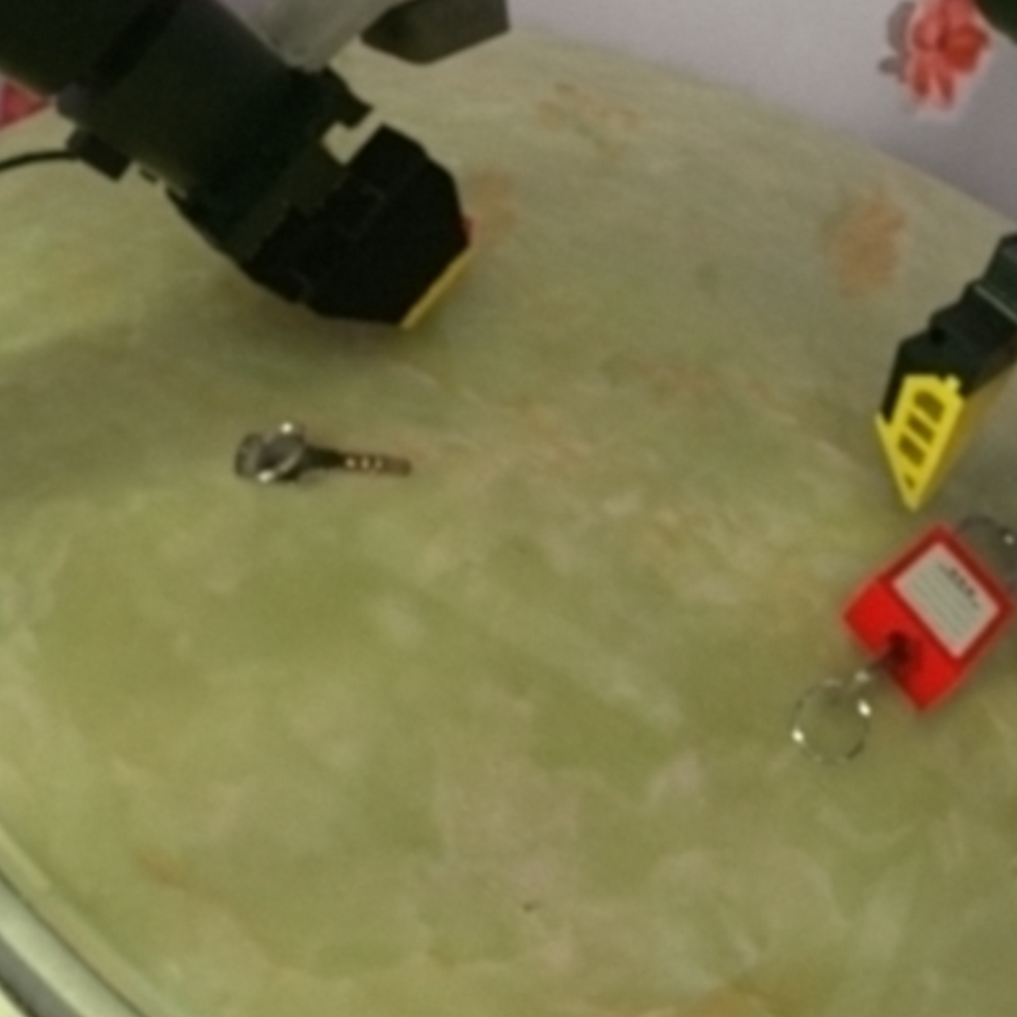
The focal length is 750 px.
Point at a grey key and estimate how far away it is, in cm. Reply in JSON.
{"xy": [285, 468], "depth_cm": 20.6}
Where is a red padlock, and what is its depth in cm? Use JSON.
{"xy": [938, 620], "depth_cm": 16.8}
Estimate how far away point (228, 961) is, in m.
0.136
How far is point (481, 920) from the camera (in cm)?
14.3
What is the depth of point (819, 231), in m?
0.347
